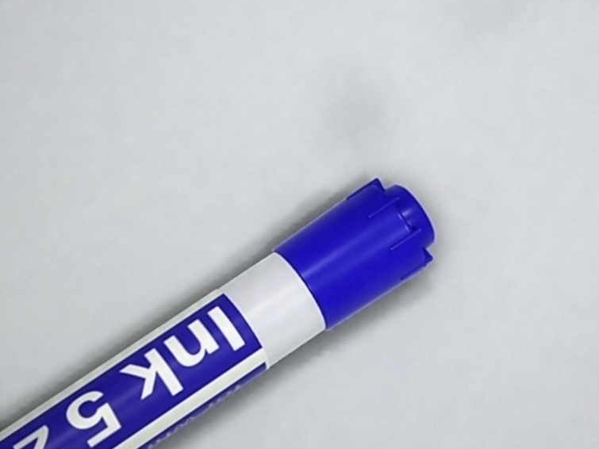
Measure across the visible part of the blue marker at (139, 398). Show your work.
Real size ≈ 1.7 cm
Endpoints: (112, 358), (166, 437)
Size in the image = √((166 - 112)² + (437 - 358)²) = 96 px
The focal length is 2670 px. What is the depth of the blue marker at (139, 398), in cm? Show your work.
Distance = focal length × real size / size in the image = 2670 × 1.7 / 96 = 47.3 cm
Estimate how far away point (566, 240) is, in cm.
51.8
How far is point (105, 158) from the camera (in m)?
0.510
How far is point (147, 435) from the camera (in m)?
0.483
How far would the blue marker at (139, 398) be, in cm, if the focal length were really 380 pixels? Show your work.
Distance = focal length × real size / size in the image = 380 × 1.7 / 96 = 6.7 cm
